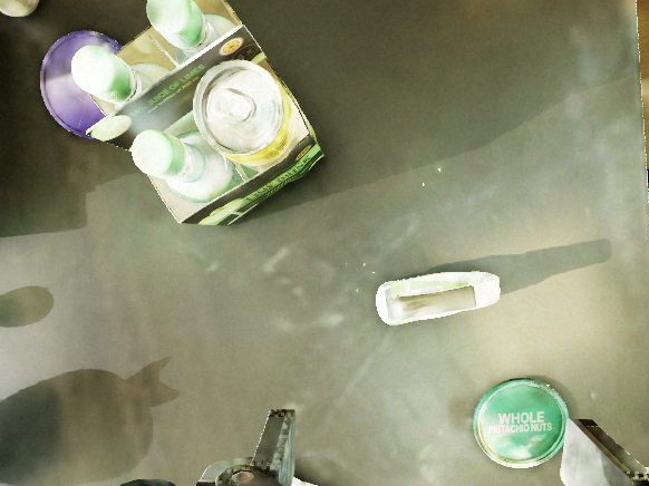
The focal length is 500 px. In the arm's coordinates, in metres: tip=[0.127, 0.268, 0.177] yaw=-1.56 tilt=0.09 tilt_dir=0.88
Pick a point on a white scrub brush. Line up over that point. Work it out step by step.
White scrub brush: pixel (437, 302)
Where the gripper would land: (398, 313)
Gap right in the image ≈ 0.030 m
Gap up in the image ≈ 0.011 m
Image right, in the arm's axes = (cos(yaw), sin(yaw)) = (cos(-1.56), sin(-1.56)) = (0.011, -1.000)
Image up, in the arm's axes = (-sin(yaw), cos(yaw)) = (1.000, 0.011)
Move = gap right · image right + gap up · image up = 0.030 · (0.011, -1.000) + 0.011 · (1.000, 0.011) = (0.011, -0.030) m
Goal = tip + move = (0.127, 0.268) + (0.011, -0.030) = (0.138, 0.238) m
Distance to move = √(0.011² + (-0.030)²) = 0.032 m
Lined up to begin with (within 0.02 m)? 0.032 ≥ 0.02, so no
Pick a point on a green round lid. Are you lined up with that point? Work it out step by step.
Green round lid: pixel (513, 424)
Where the gripper would land: (398, 313)
Gap right in the image ≈ 0.116 m
Gap up in the image ≈ -0.110 m
Image right, in the arm's axes = (cos(yaw), sin(yaw)) = (cos(-1.56), sin(-1.56)) = (0.011, -1.000)
Image up, in the arm's axes = (-sin(yaw), cos(yaw)) = (1.000, 0.011)
Move = gap right · image right + gap up · image up = 0.116 · (0.011, -1.000) + (-0.110) · (1.000, 0.011) = (-0.109, -0.117) m
Goal = tip + move = (0.127, 0.268) + (-0.109, -0.117) = (0.018, 0.151) m
Distance to move = √((-0.109)² + (-0.117)²) = 0.160 m
Lined up (within 0.02 m)? 0.160 ≥ 0.02, so no
